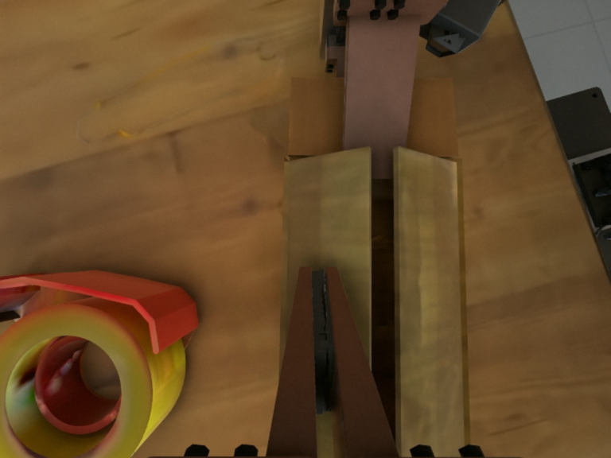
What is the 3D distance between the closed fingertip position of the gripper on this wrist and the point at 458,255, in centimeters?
6.9

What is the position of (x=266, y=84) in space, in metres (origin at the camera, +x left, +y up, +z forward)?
(0.033, 0.123, 0.235)

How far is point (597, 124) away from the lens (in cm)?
64.1

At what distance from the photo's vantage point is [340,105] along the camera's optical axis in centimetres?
13.3

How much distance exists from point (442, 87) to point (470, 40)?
0.068 feet

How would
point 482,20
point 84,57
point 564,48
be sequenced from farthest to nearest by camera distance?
point 564,48, point 84,57, point 482,20

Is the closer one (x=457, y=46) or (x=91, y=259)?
(x=457, y=46)

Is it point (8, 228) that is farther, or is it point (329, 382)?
point (8, 228)

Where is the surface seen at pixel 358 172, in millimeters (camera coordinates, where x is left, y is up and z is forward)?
(-22, 23, 112)

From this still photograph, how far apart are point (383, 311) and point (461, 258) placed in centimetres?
10.4

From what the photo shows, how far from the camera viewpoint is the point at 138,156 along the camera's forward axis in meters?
0.233

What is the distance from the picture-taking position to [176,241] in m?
0.226

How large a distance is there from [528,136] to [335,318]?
252 millimetres

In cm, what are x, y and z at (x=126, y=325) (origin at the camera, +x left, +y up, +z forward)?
(11.4, -6.2, 17.6)

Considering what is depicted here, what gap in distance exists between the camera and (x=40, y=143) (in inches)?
9.27

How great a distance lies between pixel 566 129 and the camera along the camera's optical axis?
642mm

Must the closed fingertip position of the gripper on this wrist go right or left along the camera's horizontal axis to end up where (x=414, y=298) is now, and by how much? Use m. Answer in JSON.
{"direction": "right", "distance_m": 0.038}

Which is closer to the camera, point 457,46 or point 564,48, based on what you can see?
point 457,46

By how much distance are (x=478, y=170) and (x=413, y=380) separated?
0.189 metres

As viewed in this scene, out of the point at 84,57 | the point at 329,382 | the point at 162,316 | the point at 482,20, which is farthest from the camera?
the point at 84,57

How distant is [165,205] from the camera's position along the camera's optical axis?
0.750 feet

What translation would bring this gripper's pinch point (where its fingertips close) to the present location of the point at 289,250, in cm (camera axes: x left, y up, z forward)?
(1.2, 1.6, 2.2)

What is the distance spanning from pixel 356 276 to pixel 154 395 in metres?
0.157

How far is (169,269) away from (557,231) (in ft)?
1.030

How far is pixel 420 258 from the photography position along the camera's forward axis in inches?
4.39

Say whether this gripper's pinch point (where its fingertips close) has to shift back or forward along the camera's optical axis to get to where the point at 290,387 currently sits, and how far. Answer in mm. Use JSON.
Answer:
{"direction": "back", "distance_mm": 46}

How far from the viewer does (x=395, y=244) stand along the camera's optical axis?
10.8 cm
